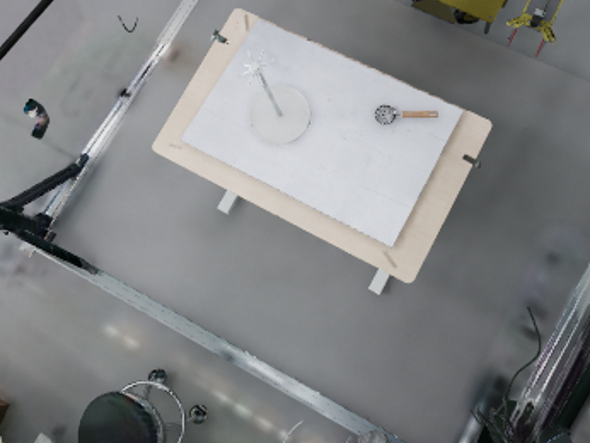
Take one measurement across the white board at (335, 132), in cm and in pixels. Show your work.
True size ≈ 79.1 cm
Edge pixels: (222, 75), (427, 179)
Size in the image = sqrt((427 - 222)^2 + (179 - 75)^2) = 230 px
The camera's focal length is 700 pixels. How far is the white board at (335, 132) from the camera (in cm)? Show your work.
Depth = focal length * true size / size in the image = 700 * 79.1 / 230 = 240.7 cm
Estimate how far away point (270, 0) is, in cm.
318.0
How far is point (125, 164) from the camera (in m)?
3.06
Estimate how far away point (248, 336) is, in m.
2.79
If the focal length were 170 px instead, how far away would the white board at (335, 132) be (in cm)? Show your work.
Depth = focal length * true size / size in the image = 170 * 79.1 / 230 = 58.5 cm
